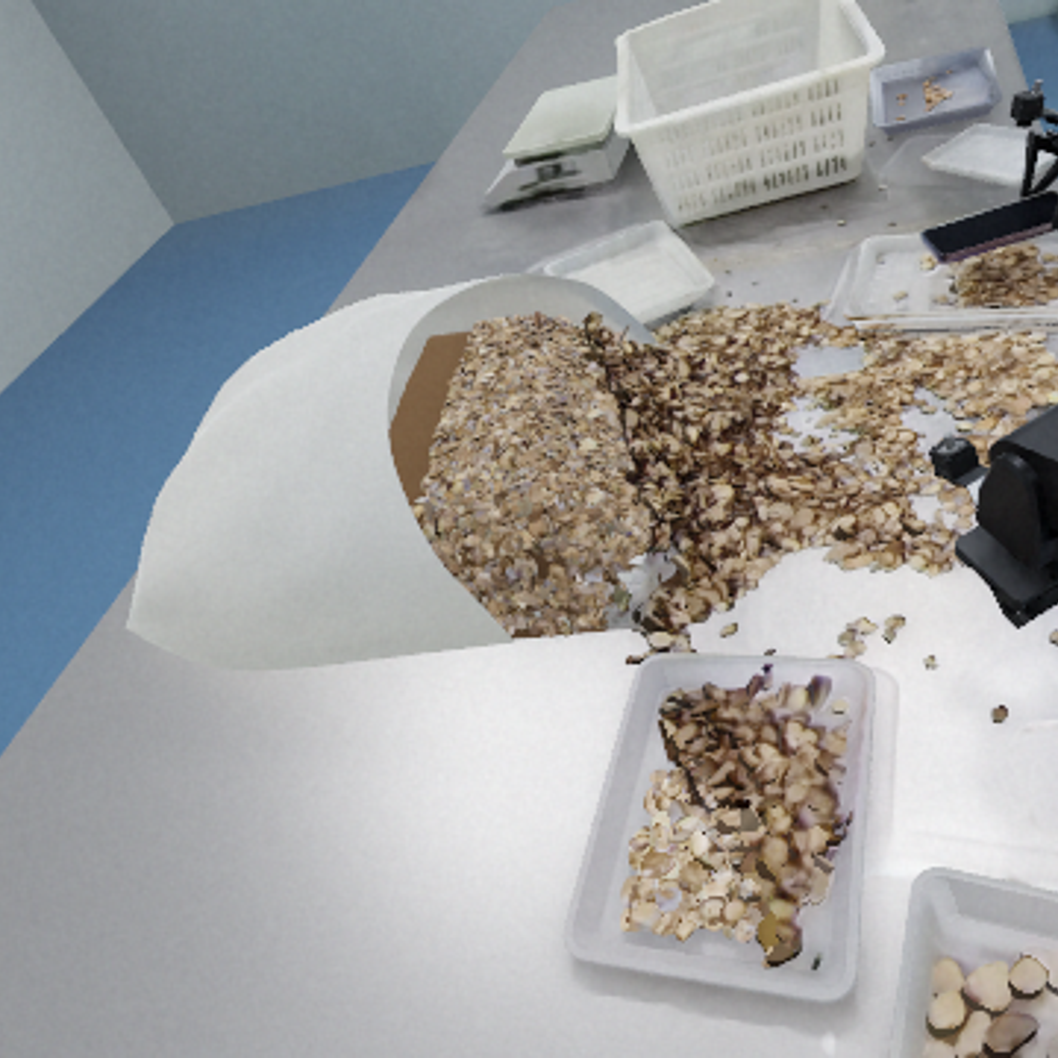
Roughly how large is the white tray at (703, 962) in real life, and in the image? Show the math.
Physical span ≈ 26.9 cm
Opposite edges: (709, 983), (730, 656)
Span in the image = sqrt((730 - 709)^2 + (983 - 656)^2) = 328 px
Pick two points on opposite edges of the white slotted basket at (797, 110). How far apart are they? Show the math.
Physical span ≈ 35.7 cm
Opposite edges: (623, 135), (869, 69)
Span in the image = sqrt((869 - 623)^2 + (135 - 69)^2) = 255 px
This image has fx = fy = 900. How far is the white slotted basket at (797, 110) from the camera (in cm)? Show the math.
Distance = focal length * physical span / span in the image = 900 * 35.7 / 255 = 126.0 cm
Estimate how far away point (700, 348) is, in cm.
115.1
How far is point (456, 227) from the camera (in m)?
1.735
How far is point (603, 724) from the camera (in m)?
0.805
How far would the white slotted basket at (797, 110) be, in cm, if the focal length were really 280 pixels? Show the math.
Distance = focal length * physical span / span in the image = 280 * 35.7 / 255 = 39.2 cm
